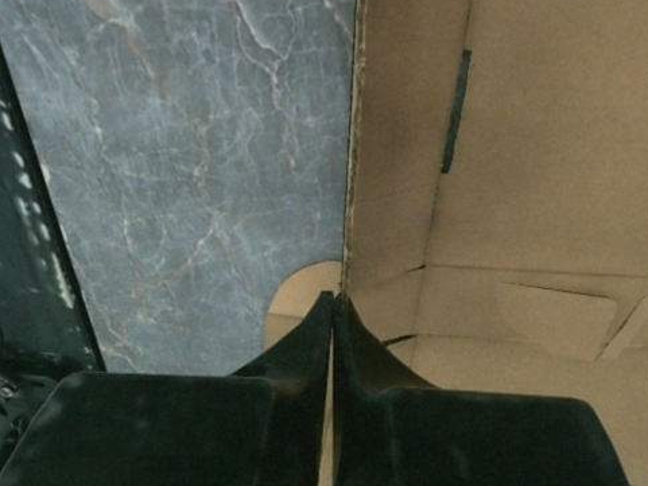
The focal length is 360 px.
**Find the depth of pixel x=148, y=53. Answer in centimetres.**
17.5 centimetres

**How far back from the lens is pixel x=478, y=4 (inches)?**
5.9 inches

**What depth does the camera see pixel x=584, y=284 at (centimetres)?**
21.7 centimetres

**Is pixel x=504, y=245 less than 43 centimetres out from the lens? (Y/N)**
Y

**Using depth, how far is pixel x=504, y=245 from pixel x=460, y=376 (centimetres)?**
11.7 centimetres

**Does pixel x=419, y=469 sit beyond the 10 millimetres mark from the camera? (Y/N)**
Y

